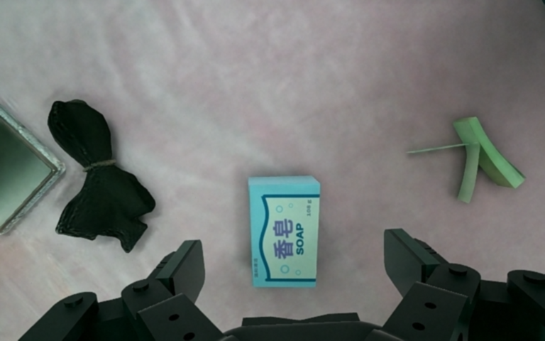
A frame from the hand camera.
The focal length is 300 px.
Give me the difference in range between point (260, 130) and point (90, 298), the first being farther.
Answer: 19.1 centimetres.
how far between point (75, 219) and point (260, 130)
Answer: Around 17.5 centimetres, point to point.
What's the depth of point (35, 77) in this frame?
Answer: Roughly 28.2 centimetres.
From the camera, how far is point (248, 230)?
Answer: I'd estimate 30.4 centimetres.
